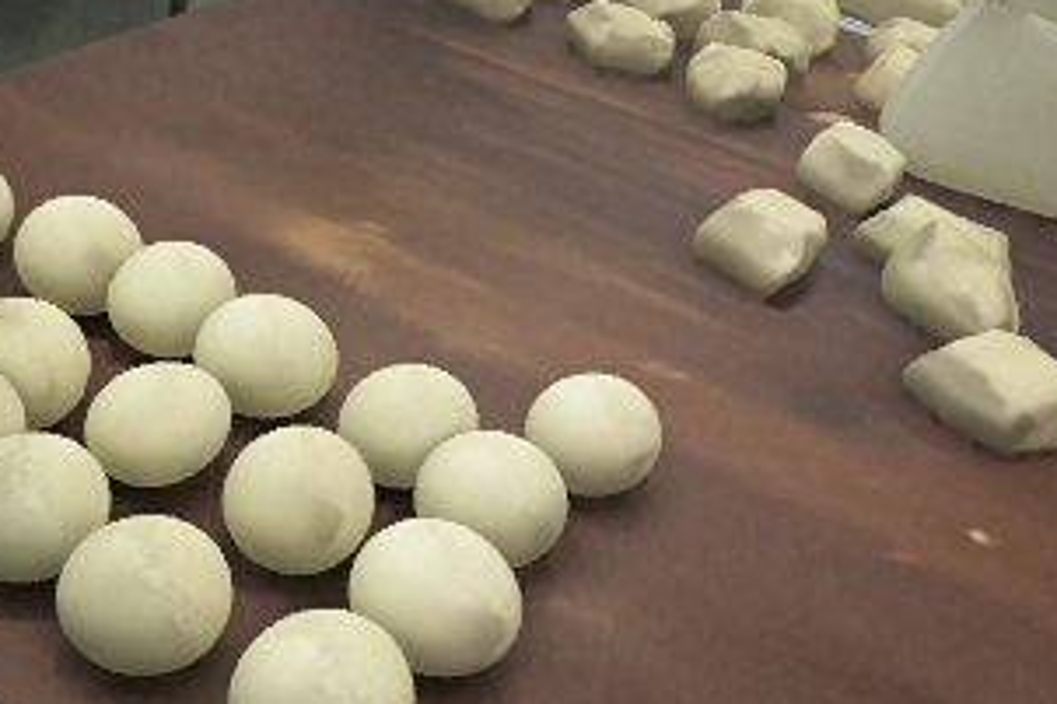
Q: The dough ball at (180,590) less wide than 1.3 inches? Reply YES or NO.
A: NO
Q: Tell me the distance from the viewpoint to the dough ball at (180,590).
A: roughly 16.1 inches
